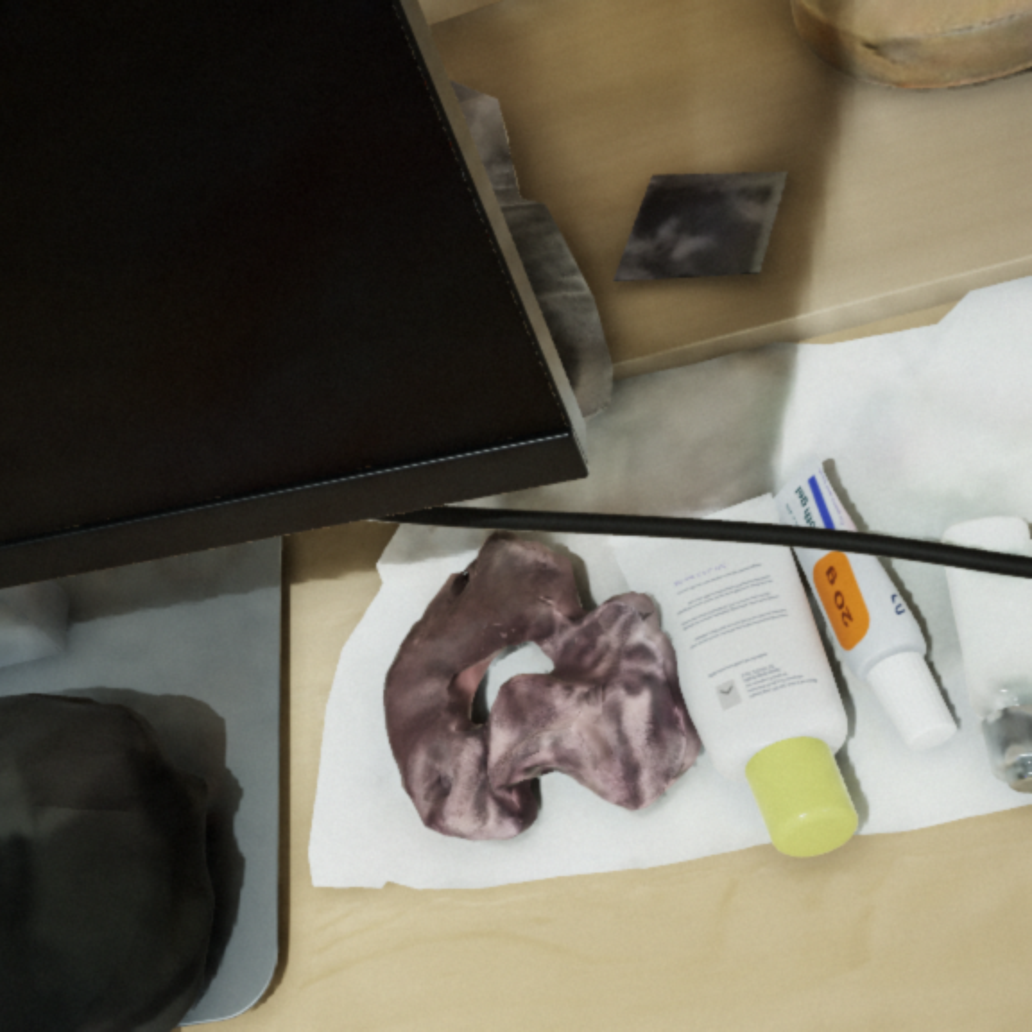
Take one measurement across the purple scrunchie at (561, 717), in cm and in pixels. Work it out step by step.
Physical size ≈ 9.2 cm
Edges: (385, 724), (669, 640)
Size in pixels = √((669 − 385)² + (724 − 640)²) = 296 px
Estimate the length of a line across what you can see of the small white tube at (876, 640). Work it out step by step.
Physical size ≈ 2.3 cm
Edges: (842, 657), (917, 622)
Size in pixels = √((917 − 842)² + (657 − 622)²) = 83 px
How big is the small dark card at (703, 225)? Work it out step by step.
Physical size ≈ 5.2 cm
Edges: (632, 227), (773, 224)
Size in pixels = √((773 − 632)² + (227 − 224)²) = 141 px
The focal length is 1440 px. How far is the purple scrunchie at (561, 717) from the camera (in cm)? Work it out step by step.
Depth = focal length × physical size ÷ size in pixels = 1440 × 9.2 ÷ 296 = 44.8 cm
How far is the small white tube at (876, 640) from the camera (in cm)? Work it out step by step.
Depth = focal length × physical size ÷ size in pixels = 1440 × 2.3 ÷ 83 = 39.9 cm
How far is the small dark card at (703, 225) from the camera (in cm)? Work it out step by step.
Depth = focal length × physical size ÷ size in pixels = 1440 × 5.2 ÷ 141 = 53.1 cm
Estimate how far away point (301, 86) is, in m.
0.23
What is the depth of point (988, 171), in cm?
50.0
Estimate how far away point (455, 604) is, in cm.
46.6
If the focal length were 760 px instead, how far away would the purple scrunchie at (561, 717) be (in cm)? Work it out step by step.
Depth = focal length × physical size ÷ size in pixels = 760 × 9.2 ÷ 296 = 23.6 cm
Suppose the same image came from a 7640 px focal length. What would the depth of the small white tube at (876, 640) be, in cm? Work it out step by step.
Depth = focal length × physical size ÷ size in pixels = 7640 × 2.3 ÷ 83 = 211.7 cm
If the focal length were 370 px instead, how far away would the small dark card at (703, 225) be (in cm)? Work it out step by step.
Depth = focal length × physical size ÷ size in pixels = 370 × 5.2 ÷ 141 = 13.6 cm
